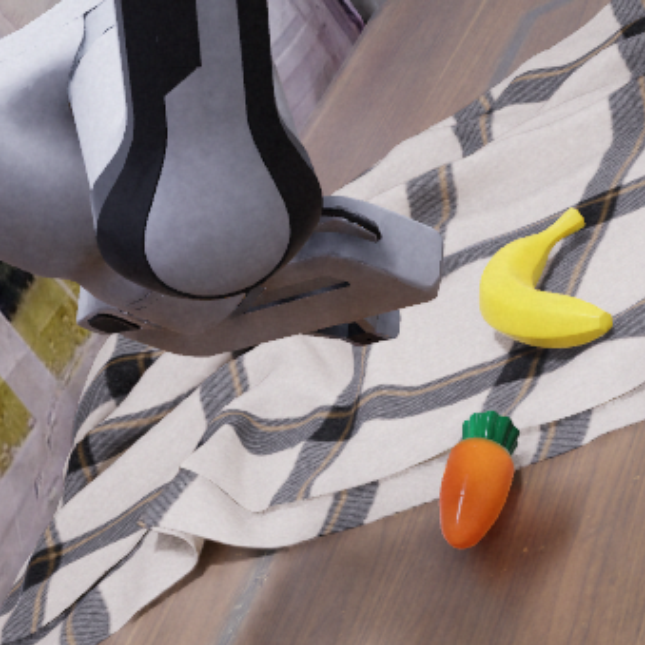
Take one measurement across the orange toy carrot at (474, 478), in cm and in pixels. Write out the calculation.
Real size ≈ 3.8 cm
Edge pixels: (445, 469), (508, 490)
Apparent size = √((508 - 445)² + (490 - 469)²) = 66 px
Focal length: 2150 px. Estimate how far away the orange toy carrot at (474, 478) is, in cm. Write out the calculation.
Distance from the camera = focal length · real size / apparent size = 2150 · 3.8 / 66 = 123.8 cm
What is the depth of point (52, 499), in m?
1.646
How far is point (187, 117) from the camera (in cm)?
88.7
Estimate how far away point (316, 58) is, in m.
2.065
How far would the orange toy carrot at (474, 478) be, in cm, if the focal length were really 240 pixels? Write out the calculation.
Distance from the camera = focal length · real size / apparent size = 240 · 3.8 / 66 = 13.8 cm
